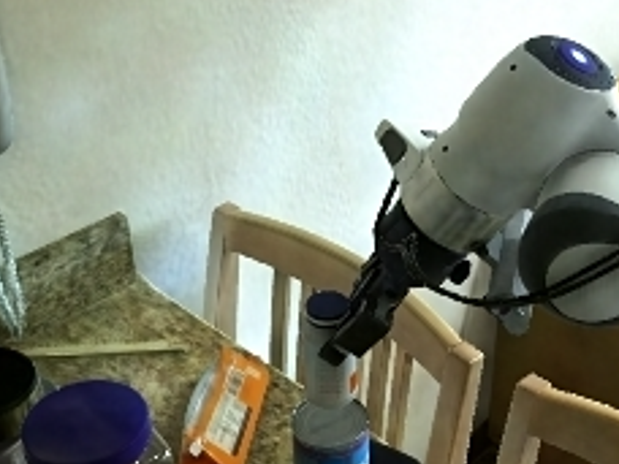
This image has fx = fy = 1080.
Operator: What is the depth value of the spot at pixel (392, 74)?
A. 2.793 m
B. 1.732 m
Robot: B
Operator: I want the one farther from the camera, the orange snack package @ (237, 411) or the spot at pixel (346, 299).
A. the spot at pixel (346, 299)
B. the orange snack package @ (237, 411)
Robot: B
Operator: Depth reading at the spot at pixel (28, 386)?
A. 1.137 m
B. 0.236 m
C. 0.519 m
Robot: A
Operator: What is the depth value of the spot at pixel (36, 459)?
A. 2.073 m
B. 0.979 m
Robot: B
Operator: Along the viewing direction, how far away is the spot at pixel (503, 348)?
A. 2.259 m
B. 1.120 m
C. 9.198 m
D. 4.559 m
Robot: A
Operator: Pick the nearer of the spot at pixel (28, 12) and the spot at pixel (139, 402).
A. the spot at pixel (139, 402)
B. the spot at pixel (28, 12)
Robot: A
Operator: Give the 3D distance separating the spot at pixel (503, 348) and the orange snack package @ (237, 411).
A. 1.137 m
B. 0.635 m
Robot: A
